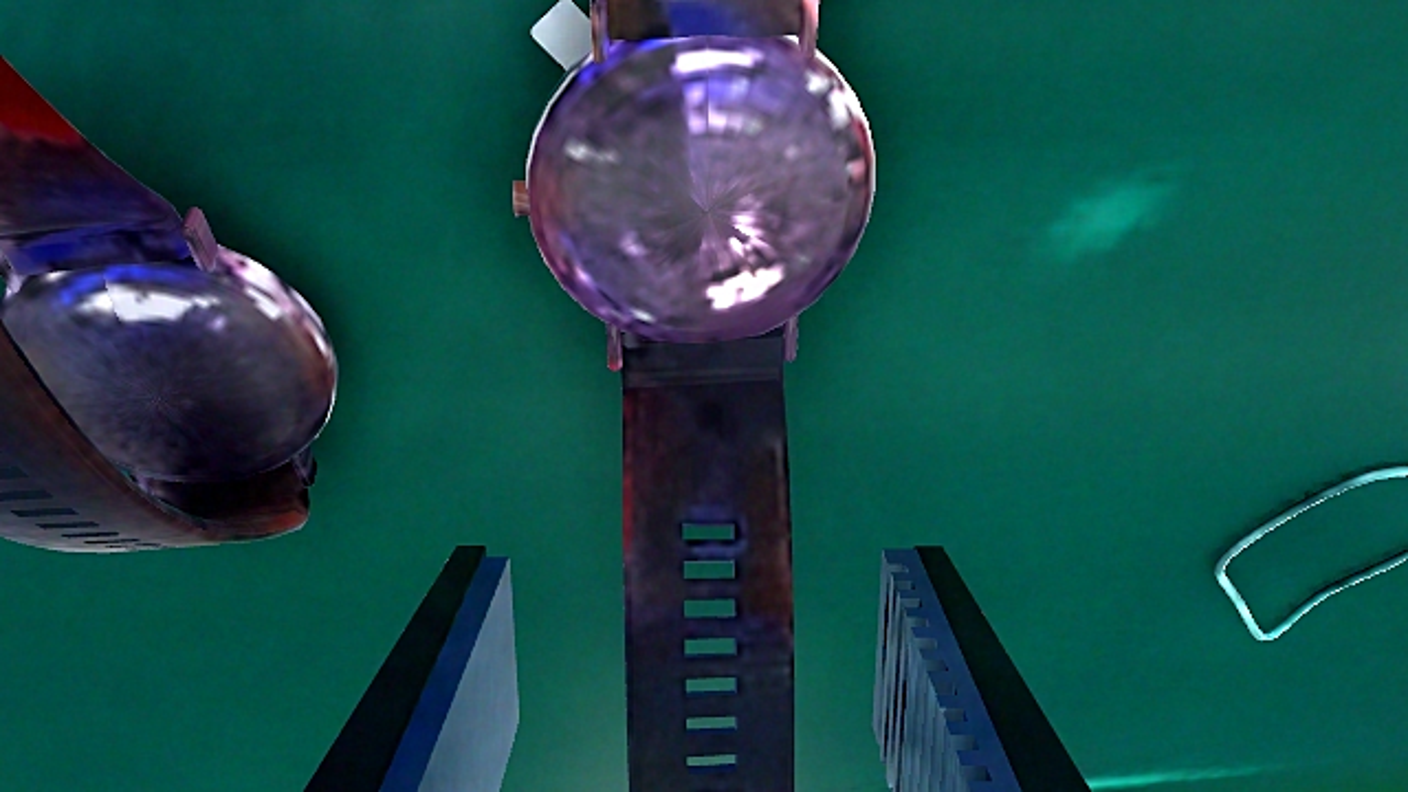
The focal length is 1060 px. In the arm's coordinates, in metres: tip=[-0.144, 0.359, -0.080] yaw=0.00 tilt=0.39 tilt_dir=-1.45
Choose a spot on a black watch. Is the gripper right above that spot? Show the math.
Black watch: pixel (674, 199)
Spot straight below the gripper: (694, 540)
Gap right in the image ≈ -0.002 m
Gap up in the image ≈ 0.039 m
Image right, in the arm's axes = (cos(yaw), sin(yaw)) = (cos(0.00), sin(0.00)) = (1.000, 0.000)
Image up, in the arm's axes = (-sin(yaw), cos(yaw)) = (0.000, 1.000)
Move = gap right × image right + gap up × image up = -0.002 × (1.000, 0.000) + 0.039 × (0.000, 1.000) = (-0.002, 0.039) m
Goal = tip + move = (-0.144, 0.359) + (-0.002, 0.039) = (-0.146, 0.398) m
Distance to move = √((-0.002)² + 0.039²) = 0.039 m
Lined up (within 0.02 m)? 0.039 ≥ 0.02, so no
